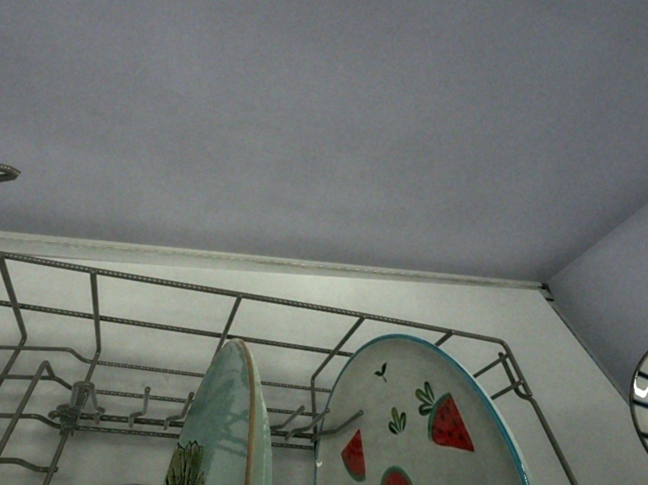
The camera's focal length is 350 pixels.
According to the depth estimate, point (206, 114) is 38.7 cm from the camera.
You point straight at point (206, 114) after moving 8.7 cm to the left and 12.5 cm up.
